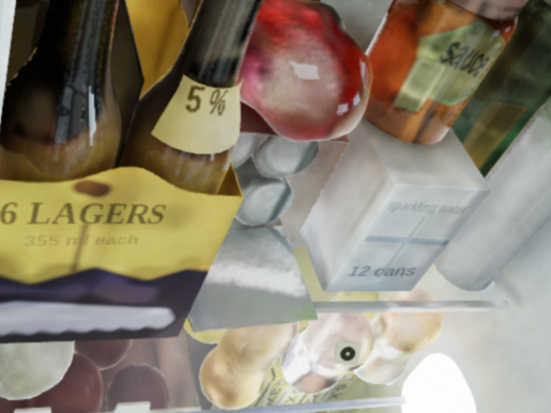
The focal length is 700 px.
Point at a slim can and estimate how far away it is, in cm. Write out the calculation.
Position in the image: (550, 158)
Edge pixels: (491, 169), (549, 219)
Apparent span = √((549 − 491)² + (219 − 169)²) = 77 px
Actual span ≈ 5.6 cm
Distance from the camera = focal length × actual span / apparent span = 700 × 5.6 / 77 = 50.9 cm
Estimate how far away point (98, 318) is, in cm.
41.0
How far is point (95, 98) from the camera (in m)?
0.312
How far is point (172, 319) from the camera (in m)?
0.431
